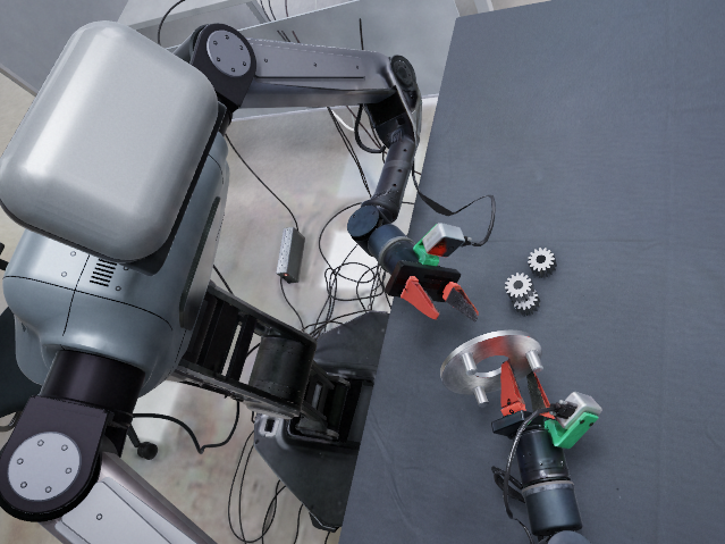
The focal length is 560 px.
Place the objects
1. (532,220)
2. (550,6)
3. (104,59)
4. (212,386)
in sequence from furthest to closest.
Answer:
(550,6)
(212,386)
(532,220)
(104,59)

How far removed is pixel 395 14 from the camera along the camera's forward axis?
1.590m

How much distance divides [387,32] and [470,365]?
1273mm

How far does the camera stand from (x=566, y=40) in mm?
1091

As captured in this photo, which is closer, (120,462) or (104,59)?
(104,59)

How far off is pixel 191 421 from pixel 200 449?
142.5cm

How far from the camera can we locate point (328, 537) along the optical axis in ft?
5.912

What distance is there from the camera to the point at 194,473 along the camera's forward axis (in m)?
2.135

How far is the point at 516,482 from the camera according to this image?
2.295ft

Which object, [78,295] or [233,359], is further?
[233,359]

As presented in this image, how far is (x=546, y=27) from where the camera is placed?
44.39 inches

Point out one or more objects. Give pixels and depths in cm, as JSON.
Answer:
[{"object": "silver carrier plate", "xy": [475, 351], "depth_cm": 70.2}]

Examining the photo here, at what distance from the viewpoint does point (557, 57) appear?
3.552 ft

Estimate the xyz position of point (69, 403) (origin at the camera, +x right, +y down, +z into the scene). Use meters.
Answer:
(-0.275, 0.124, 0.541)

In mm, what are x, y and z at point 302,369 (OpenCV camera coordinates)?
(-129, 211, 1225)

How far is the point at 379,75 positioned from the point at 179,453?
1.799 metres

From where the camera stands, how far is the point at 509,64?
1.128 meters

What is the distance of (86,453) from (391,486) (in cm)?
48.1
